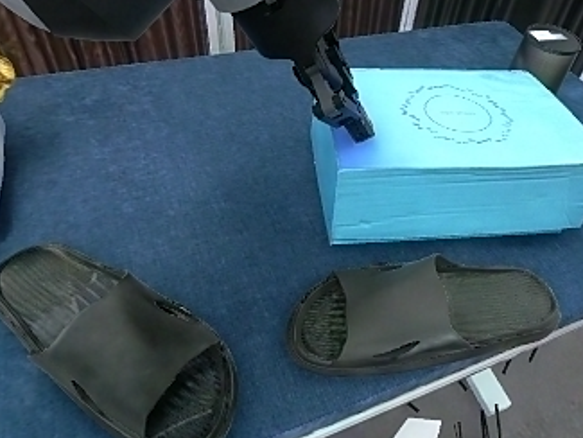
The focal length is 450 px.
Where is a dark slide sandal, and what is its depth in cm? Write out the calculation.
Location: (461, 307)
Edges: (285, 334), (552, 291)
Apparent size = √((552 - 285)² + (334 - 291)²) = 270 px
Physical size ≈ 26.9 cm
Distance = focal length × physical size / apparent size = 450 × 26.9 / 270 = 44.8 cm
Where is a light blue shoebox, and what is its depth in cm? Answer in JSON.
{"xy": [422, 157], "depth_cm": 43.3}
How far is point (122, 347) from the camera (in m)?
0.347
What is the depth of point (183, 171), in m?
0.559
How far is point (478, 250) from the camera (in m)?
0.518
